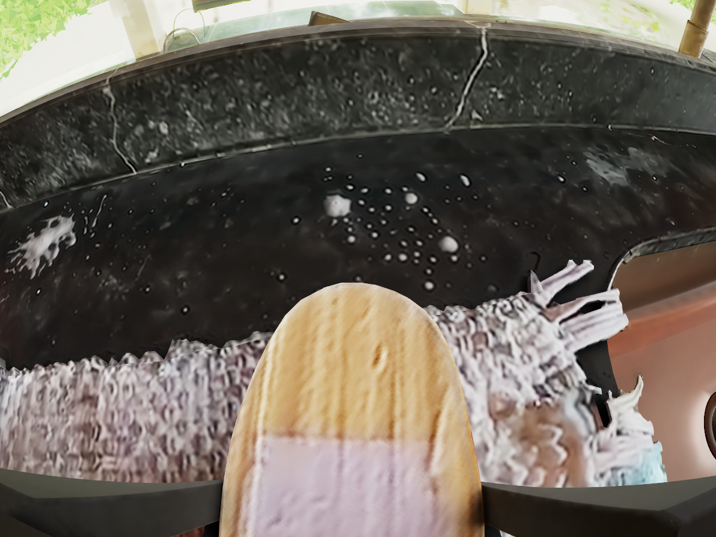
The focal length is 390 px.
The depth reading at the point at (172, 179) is twenty-four centimetres.
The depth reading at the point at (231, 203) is twenty-two centimetres.
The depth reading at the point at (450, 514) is seven centimetres.
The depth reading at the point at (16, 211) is twenty-three centimetres.
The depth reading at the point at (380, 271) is nineteen centimetres.
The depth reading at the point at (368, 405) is nine centimetres.
